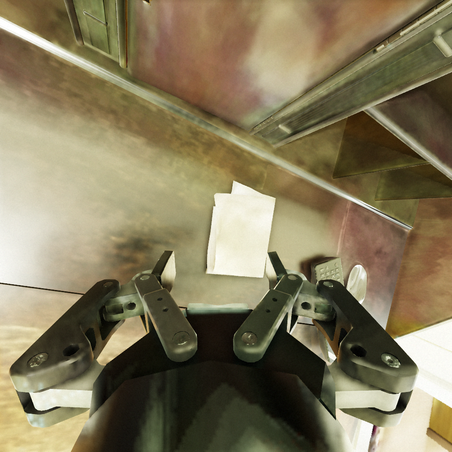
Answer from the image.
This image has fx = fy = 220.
The forward offset of the paper napkin @ <250, 235> from the gripper's fingertips along the gripper's axis is 11cm.
The side of the gripper that point <319, 67> is on is the right.
From the end effector fingertips to point <21, 248> it is 19cm.
To bring the tool in line with the paper napkin @ <250, 235>, nudge it right.
